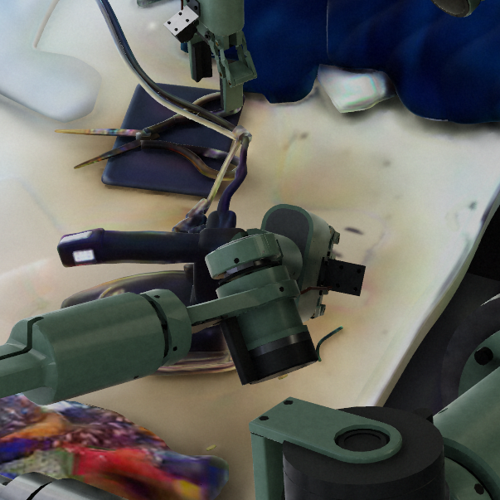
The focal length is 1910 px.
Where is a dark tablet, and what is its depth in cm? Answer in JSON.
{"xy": [150, 166], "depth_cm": 212.5}
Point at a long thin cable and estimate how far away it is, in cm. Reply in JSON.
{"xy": [112, 26], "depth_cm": 209.1}
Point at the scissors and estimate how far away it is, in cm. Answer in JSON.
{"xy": [143, 137], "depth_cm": 215.9}
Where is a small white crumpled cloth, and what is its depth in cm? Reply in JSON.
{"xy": [368, 90], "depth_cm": 222.8}
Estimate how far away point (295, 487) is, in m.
0.975
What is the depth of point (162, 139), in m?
2.165
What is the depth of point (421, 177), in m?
2.122
